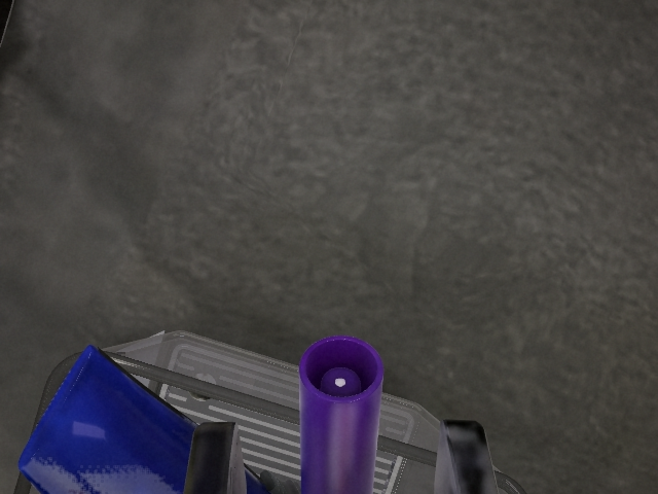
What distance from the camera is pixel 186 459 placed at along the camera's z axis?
0.526 feet

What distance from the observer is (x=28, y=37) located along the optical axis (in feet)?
0.72

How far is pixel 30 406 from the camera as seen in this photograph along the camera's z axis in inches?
8.95

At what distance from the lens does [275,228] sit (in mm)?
224

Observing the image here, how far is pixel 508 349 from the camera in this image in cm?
22.8

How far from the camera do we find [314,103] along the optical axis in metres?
0.22

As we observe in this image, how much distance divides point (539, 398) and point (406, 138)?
8.8 cm

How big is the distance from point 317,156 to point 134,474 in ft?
0.34

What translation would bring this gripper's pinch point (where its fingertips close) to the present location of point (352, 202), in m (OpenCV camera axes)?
(0.005, -0.049, 0.092)

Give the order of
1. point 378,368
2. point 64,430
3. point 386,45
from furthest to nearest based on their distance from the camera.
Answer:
point 386,45 > point 64,430 > point 378,368

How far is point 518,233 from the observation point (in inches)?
8.86

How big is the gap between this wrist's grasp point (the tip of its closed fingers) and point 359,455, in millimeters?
3

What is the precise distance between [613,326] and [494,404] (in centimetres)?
4.2

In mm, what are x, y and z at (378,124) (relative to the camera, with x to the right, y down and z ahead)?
(14, -36, 221)

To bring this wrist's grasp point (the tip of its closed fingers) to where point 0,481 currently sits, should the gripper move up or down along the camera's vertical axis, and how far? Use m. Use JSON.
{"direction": "down", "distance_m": 0.035}

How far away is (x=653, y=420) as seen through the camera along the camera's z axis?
23.1 cm

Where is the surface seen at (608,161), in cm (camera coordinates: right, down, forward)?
(8.1, -2.5, 22.3)

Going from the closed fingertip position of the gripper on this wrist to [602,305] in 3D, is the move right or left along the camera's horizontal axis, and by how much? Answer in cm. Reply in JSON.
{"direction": "right", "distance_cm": 7.9}

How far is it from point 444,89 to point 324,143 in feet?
0.12

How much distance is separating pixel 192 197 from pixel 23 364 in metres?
0.07

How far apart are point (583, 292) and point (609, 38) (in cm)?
7.4

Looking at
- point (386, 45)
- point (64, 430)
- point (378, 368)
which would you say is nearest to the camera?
point (378, 368)

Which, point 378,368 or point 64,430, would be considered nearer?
point 378,368

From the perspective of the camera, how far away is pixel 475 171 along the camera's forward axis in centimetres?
22.3

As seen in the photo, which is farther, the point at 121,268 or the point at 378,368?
the point at 121,268

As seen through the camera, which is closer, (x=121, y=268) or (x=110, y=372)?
(x=110, y=372)

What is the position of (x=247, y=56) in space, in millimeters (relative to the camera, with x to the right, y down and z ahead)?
(-23, -55, 219)
